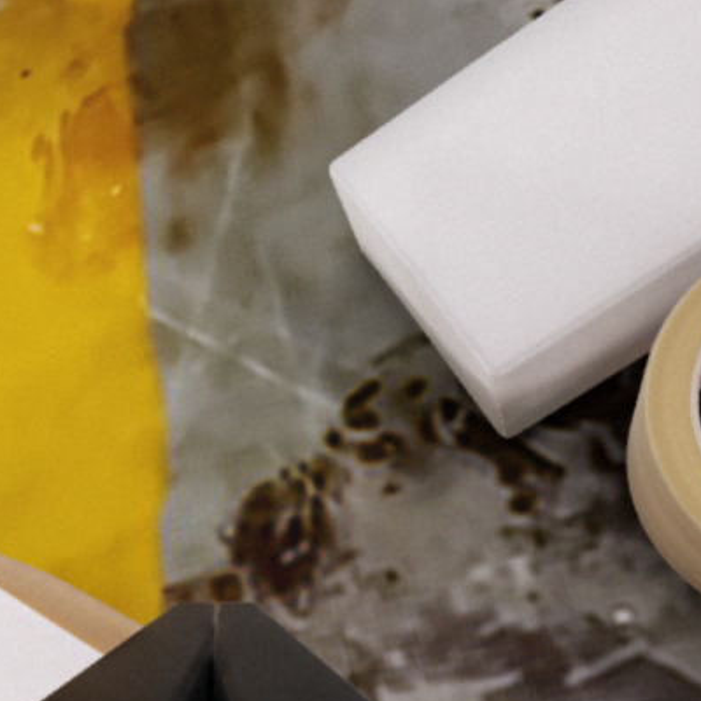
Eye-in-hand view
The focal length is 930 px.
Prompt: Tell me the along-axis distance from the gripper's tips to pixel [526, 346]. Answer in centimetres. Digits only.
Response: 15.5

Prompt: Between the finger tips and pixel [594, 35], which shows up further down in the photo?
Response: the finger tips

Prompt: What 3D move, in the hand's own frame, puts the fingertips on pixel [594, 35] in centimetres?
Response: right 10.5; up 8.9; forward 20.1

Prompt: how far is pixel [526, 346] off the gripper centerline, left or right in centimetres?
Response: right 7.9

